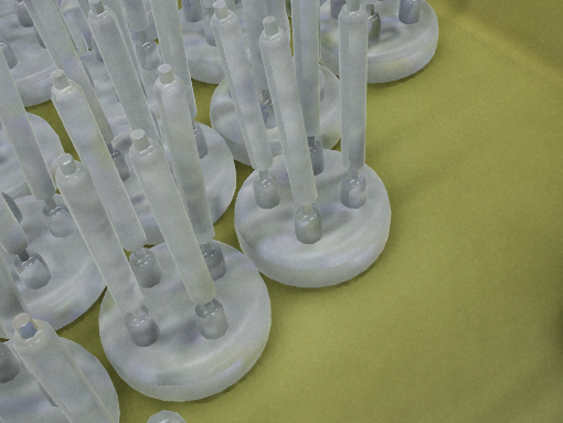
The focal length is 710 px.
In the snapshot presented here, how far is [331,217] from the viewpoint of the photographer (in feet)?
0.521

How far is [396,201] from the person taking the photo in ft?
0.569

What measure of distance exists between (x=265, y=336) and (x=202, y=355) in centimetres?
1.5

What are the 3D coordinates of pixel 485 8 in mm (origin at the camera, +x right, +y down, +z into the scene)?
(60, -60, 208)

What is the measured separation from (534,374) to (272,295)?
2.25 inches

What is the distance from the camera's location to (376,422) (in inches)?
5.51

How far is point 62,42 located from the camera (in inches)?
5.50

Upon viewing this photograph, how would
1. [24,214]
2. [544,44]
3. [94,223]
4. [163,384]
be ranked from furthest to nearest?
1. [544,44]
2. [24,214]
3. [163,384]
4. [94,223]

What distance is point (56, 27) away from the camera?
137 millimetres

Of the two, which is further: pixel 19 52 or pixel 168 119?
pixel 19 52

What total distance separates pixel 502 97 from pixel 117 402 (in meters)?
0.126

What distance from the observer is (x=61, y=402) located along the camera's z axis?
0.093m

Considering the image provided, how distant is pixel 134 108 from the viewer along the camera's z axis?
142 millimetres

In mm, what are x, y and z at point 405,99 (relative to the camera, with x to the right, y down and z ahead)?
(34, -31, 195)

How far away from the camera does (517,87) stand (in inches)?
7.64

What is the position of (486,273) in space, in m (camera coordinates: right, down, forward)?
(0.046, 0.014, 0.159)

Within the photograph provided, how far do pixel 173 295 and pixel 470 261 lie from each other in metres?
0.067

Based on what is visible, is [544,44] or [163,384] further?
[544,44]

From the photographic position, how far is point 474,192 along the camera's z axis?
0.173 metres

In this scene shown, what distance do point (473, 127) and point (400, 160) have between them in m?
0.022

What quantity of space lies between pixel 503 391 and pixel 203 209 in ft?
0.227

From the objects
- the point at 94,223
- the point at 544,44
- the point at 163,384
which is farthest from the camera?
the point at 544,44

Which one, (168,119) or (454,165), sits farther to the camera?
(454,165)
